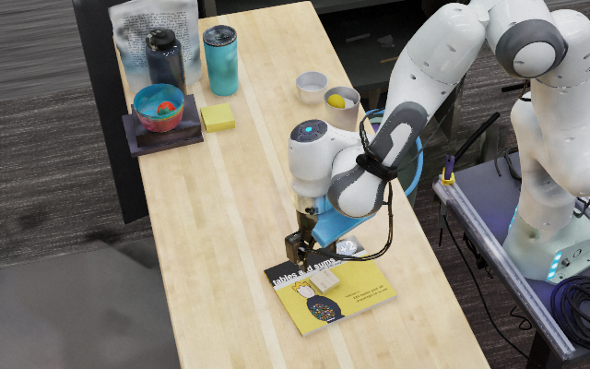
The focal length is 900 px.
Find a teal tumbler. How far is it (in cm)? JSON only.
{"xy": [219, 44], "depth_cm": 227.7}
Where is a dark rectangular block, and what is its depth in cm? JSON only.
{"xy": [128, 124], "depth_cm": 231.2}
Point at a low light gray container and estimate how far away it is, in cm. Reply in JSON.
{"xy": [306, 86], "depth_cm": 242.3}
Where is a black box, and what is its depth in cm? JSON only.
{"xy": [188, 120], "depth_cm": 225.9}
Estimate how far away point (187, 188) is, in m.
2.17
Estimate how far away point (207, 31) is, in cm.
232.6
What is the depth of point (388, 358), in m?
1.82
